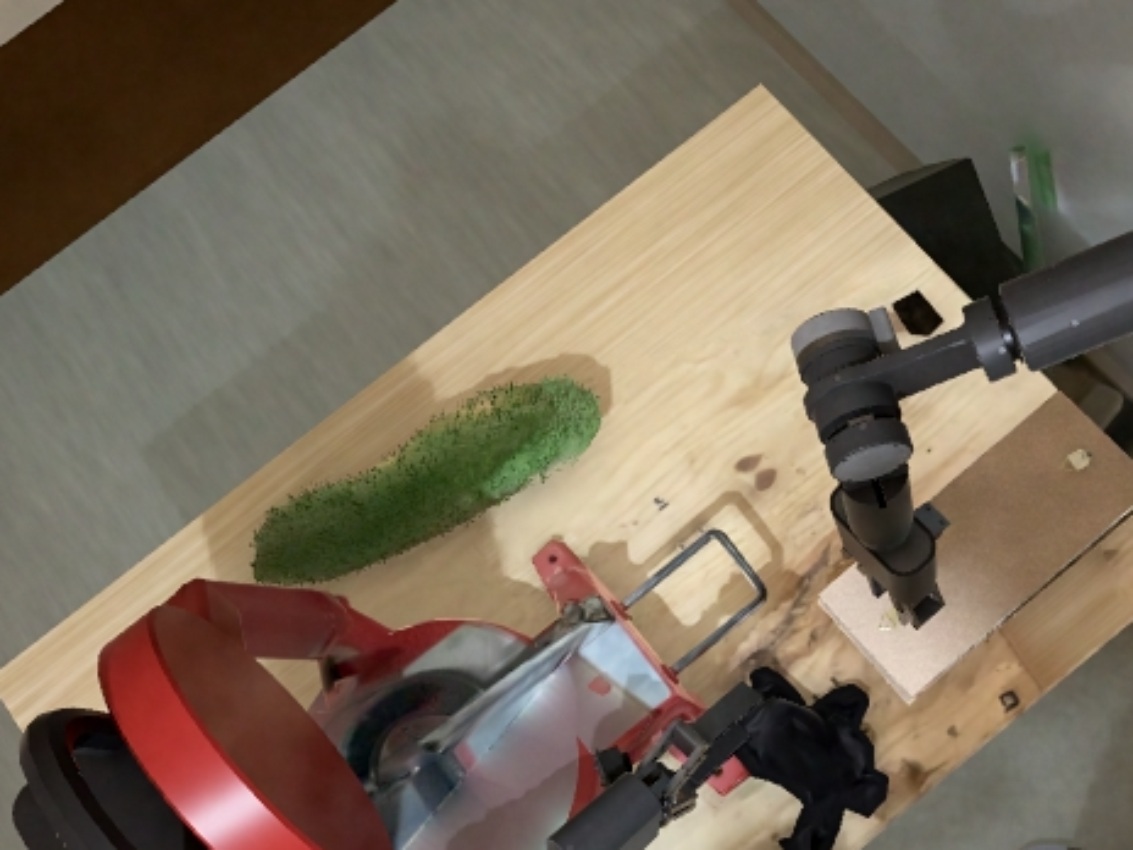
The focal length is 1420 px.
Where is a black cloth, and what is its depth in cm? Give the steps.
Position in the image: (816, 758)
Edge pixels: (792, 684), (831, 849)
Apparent size = sqrt((831 - 792)**2 + (849 - 684)**2) = 170 px
Real size ~ 15.4 cm
Distance from the camera = focal length * real size / apparent size = 1420 * 15.4 / 170 = 128.6 cm
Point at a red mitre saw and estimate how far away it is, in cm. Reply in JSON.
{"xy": [477, 785], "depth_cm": 123.4}
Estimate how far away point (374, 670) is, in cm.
126.8
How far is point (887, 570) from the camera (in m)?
1.041
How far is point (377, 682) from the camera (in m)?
1.274
